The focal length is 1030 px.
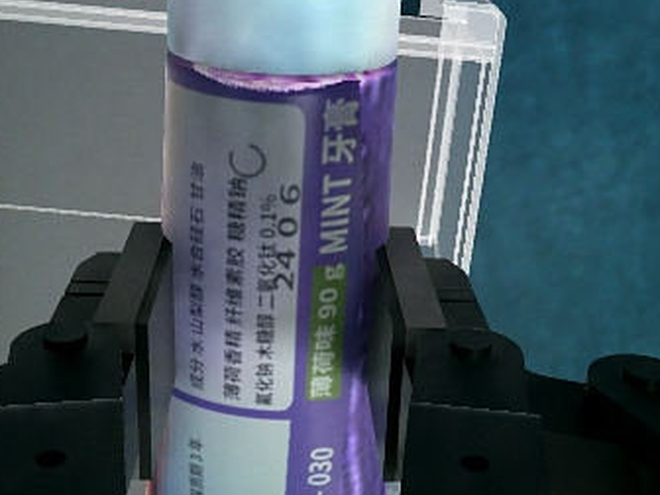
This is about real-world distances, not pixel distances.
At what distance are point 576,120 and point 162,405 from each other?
155 mm

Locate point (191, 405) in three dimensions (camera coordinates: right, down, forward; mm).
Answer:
(-21, 24, 155)

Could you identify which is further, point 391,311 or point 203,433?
point 203,433

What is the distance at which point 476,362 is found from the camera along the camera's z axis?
0.11m

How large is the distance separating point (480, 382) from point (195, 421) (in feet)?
0.20

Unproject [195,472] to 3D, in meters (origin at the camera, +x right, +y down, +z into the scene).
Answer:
(-0.021, 0.035, 0.162)

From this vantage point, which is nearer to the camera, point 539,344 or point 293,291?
point 293,291

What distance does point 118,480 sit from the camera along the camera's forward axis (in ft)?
0.27

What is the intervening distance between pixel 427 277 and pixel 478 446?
5.0 centimetres

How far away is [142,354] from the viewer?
0.12 m

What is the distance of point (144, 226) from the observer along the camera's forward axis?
0.15m

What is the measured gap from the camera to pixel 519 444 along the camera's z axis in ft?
0.29

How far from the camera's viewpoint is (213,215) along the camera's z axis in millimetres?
137

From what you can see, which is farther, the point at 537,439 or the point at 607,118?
the point at 607,118

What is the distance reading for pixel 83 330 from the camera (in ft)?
0.37

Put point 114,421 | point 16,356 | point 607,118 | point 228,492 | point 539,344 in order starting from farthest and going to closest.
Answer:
1. point 539,344
2. point 607,118
3. point 228,492
4. point 16,356
5. point 114,421

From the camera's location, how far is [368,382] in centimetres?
15.2

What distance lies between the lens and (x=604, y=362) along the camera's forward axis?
0.12m

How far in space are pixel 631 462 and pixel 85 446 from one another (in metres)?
0.06

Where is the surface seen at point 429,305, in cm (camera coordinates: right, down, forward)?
(1.2, 0.7, 12.9)

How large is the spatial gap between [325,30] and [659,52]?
15.0cm

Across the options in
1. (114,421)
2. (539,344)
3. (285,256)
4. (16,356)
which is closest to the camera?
(114,421)

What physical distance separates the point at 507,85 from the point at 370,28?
13.1cm
